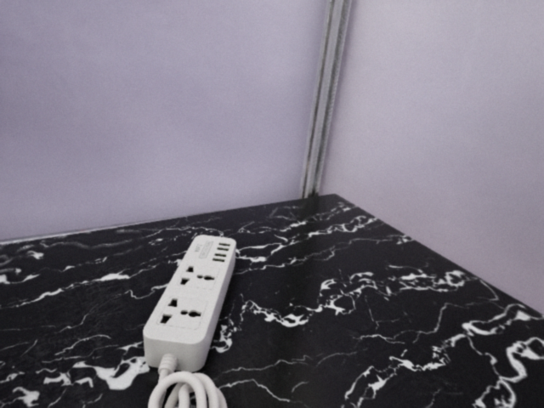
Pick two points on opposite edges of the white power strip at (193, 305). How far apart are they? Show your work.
Real span: about 5.6 cm
Opposite edges: (161, 296), (220, 314)
Span in pixels = sqrt((220 - 161)^2 + (314 - 296)^2) = 62 px
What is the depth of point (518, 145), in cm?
38.9
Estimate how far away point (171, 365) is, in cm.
25.3
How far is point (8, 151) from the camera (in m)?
0.43
